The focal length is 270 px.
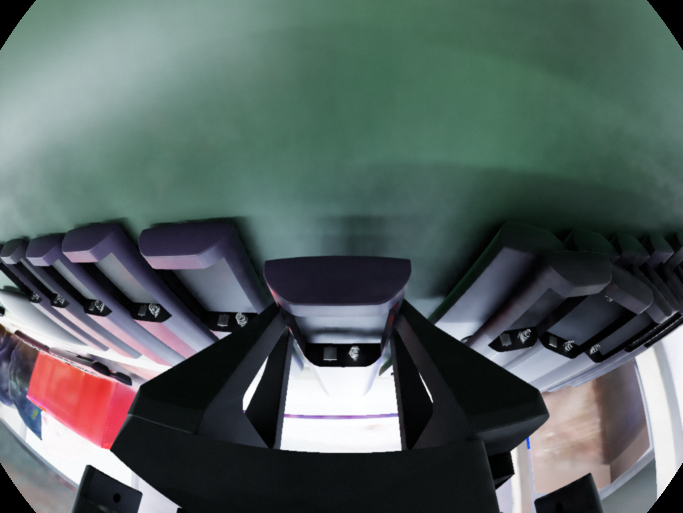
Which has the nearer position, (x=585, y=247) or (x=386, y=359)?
(x=585, y=247)

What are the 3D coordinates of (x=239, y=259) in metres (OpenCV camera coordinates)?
(-0.038, 0.001, 0.096)

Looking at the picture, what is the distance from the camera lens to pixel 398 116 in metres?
0.064

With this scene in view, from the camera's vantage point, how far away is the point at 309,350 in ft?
0.408

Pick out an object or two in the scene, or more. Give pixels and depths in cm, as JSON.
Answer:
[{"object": "black remote housing", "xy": [556, 277], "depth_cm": 7.5}, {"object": "dark purple remote housing", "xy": [347, 298], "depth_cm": 7.0}]

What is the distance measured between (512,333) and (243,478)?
14.3 cm

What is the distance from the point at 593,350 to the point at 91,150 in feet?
0.921

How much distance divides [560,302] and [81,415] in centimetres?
68.2

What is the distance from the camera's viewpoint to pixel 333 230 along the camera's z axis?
9.7 cm

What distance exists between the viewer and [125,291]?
124mm

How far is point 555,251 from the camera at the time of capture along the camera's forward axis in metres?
0.086

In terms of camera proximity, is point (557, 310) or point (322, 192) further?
point (557, 310)

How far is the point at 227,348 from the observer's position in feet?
0.212

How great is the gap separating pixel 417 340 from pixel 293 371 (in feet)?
0.505

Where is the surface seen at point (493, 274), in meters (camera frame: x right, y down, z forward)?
(0.058, 0.007, 0.094)

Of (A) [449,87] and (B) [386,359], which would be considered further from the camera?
(B) [386,359]

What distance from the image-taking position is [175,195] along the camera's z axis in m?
0.082

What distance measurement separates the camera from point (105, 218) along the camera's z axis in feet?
0.286
